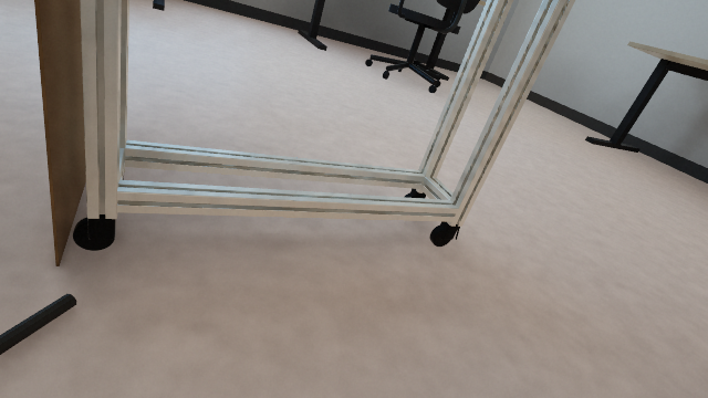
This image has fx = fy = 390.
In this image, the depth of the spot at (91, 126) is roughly 515 mm.
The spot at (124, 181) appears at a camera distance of 601 mm.
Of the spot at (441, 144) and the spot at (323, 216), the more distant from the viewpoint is the spot at (441, 144).
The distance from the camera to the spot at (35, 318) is 473 mm.
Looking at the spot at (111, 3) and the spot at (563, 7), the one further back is the spot at (563, 7).
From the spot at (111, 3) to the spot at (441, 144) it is 719 mm.
